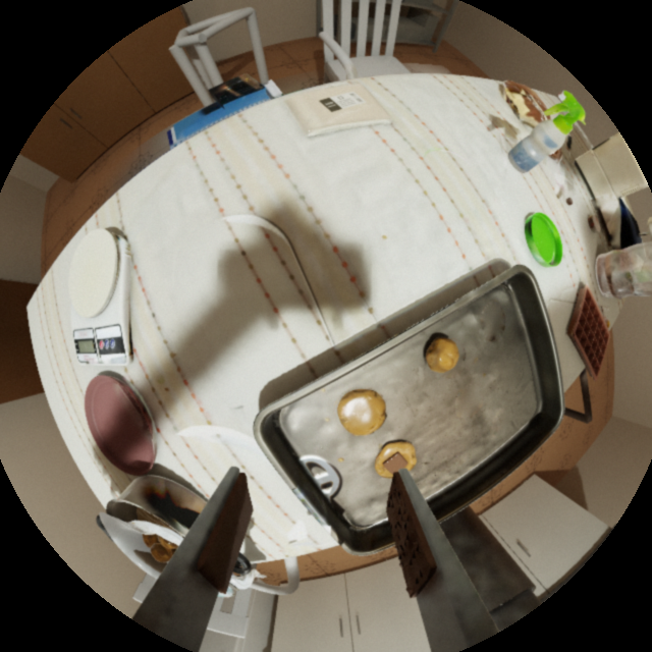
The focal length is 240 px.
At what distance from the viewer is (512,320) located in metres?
0.295

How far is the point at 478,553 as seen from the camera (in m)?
0.236

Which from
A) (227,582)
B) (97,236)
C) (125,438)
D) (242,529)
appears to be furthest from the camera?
(125,438)

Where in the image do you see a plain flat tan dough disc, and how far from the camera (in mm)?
(359,403), 283 mm

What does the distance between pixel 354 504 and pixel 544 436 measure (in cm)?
32.8

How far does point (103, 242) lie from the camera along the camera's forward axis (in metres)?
0.245

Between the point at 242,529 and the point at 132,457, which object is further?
the point at 132,457

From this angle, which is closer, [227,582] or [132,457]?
[227,582]

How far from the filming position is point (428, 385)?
0.293 meters

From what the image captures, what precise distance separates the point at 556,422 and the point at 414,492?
1.353ft

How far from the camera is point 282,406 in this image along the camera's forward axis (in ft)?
0.790

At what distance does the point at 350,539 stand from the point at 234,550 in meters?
0.329

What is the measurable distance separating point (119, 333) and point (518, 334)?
0.602m

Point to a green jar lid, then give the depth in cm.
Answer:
(544,248), 29.8 cm

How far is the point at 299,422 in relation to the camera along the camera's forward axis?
0.290m

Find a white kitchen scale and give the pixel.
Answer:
(101, 340)

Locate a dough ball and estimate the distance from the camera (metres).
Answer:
[435, 355], 0.265 metres

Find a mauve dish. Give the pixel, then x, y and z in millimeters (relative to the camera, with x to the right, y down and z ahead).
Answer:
(131, 433), at (-322, 178, 283)

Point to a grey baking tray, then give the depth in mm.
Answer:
[511,414], 298 mm

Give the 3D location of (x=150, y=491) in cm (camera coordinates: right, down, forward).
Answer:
(-26.7, 25.1, 23.8)

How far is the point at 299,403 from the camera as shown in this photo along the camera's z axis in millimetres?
289

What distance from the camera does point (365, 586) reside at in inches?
33.92

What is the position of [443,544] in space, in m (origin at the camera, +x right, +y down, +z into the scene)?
(0.033, 0.062, 0.043)
